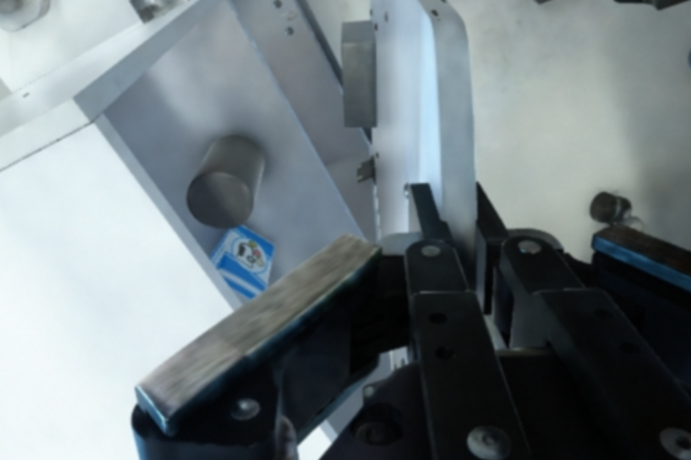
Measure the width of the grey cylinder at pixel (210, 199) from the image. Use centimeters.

4.2 cm.

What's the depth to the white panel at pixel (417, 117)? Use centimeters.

18.9 cm.

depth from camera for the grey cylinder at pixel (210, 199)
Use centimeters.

36.5 cm.

